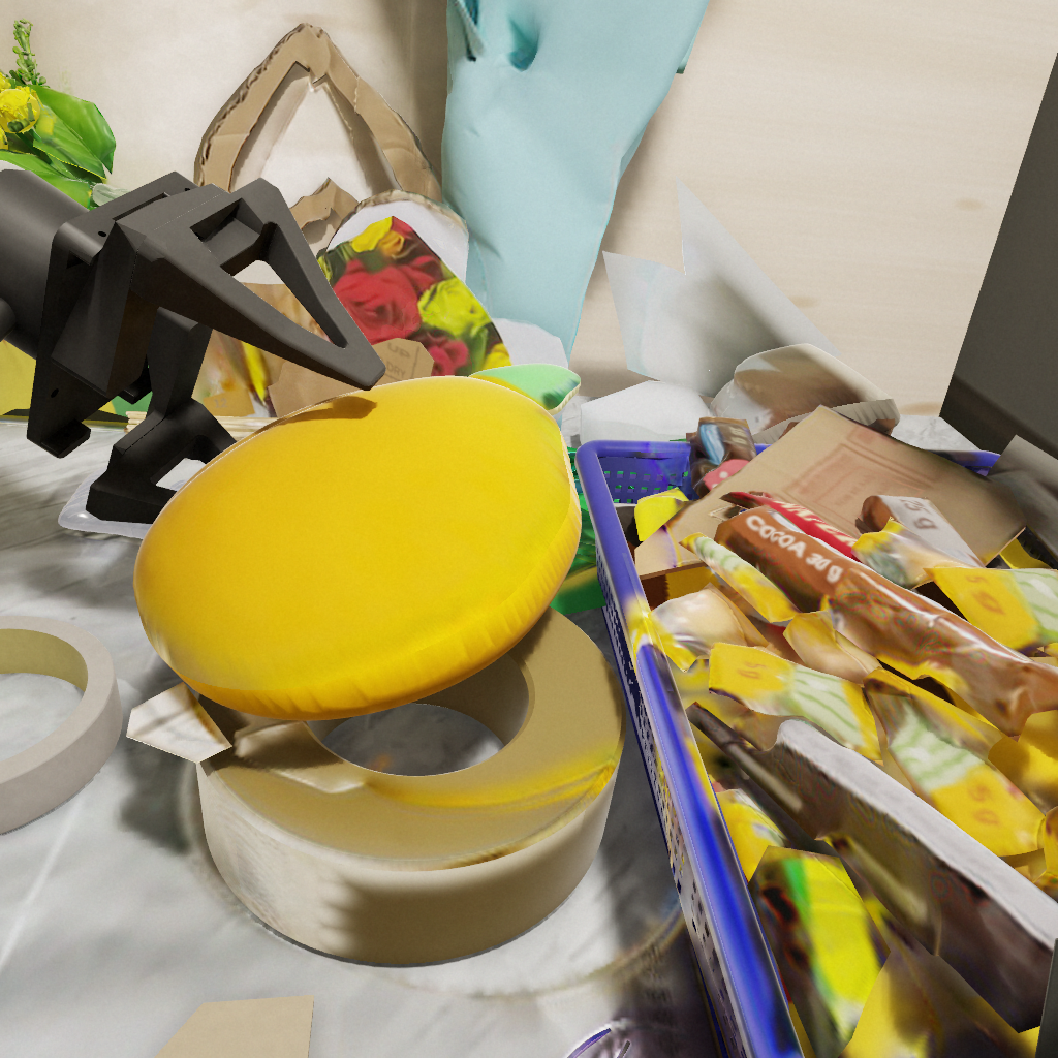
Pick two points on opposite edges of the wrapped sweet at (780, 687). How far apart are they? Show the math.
Actual size ~ 5.4 cm
Edge pixels: (708, 658), (875, 727)
Size in pixels = sqrt((875 - 708)**2 + (727 - 658)**2) = 181 px
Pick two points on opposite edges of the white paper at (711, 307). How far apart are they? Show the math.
Actual size ~ 10.6 cm
Edge pixels: (641, 373), (758, 265)
Size in pixels = sqrt((758 - 641)**2 + (373 - 265)**2) = 159 px
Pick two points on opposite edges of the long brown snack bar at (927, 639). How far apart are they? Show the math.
Actual size ~ 12.5 cm
Edge pixels: (726, 520), (1047, 710)
Size in pixels = sqrt((1047 - 726)**2 + (710 - 520)**2) = 373 px
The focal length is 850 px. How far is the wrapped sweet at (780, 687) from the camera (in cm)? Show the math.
Distance from the camera = focal length * actual size / size in pixels = 850 * 5.4 / 181 = 25.4 cm
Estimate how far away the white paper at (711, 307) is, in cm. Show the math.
Distance from the camera = focal length * actual size / size in pixels = 850 * 10.6 / 159 = 56.7 cm
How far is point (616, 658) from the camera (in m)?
0.390
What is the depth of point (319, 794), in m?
0.250
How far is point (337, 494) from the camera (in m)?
0.267
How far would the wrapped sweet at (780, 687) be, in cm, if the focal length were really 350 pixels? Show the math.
Distance from the camera = focal length * actual size / size in pixels = 350 * 5.4 / 181 = 10.4 cm
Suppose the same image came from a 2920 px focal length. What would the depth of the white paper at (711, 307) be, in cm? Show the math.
Distance from the camera = focal length * actual size / size in pixels = 2920 * 10.6 / 159 = 194.7 cm
